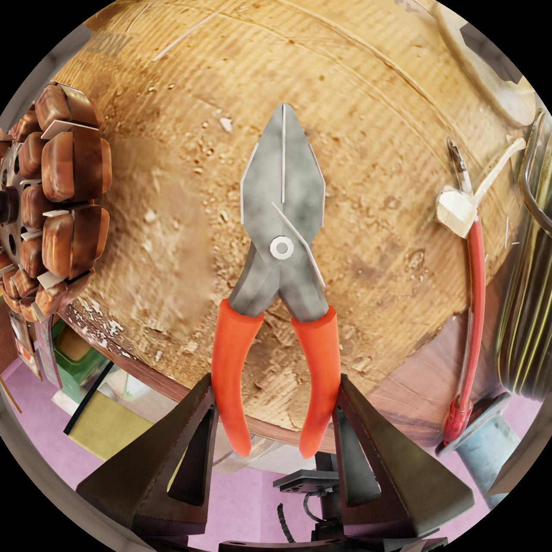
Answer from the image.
1. Depth of the long red screwdriver @ (x=474, y=237) from the viewer?
9.4 centimetres
2. Between the long red screwdriver @ (x=474, y=237) and the small cream block @ (x=450, y=204), how far is it?
3.5 centimetres
3. Is the small cream block @ (x=450, y=204) less than 20 centimetres out from the lens? Write 1 for yes and 0 for no.
1
4. The orange handled wire cutters @ (x=272, y=195) and point (x=136, y=417): which of them is farther from the lens?
point (x=136, y=417)
5. What depth would a depth sensor at the camera report for point (x=472, y=421)?
15.7 centimetres
6. Camera distance of point (x=267, y=294)?
6.6 centimetres
7. Looking at this photo, what's the depth of point (x=123, y=440)?
44.4 centimetres
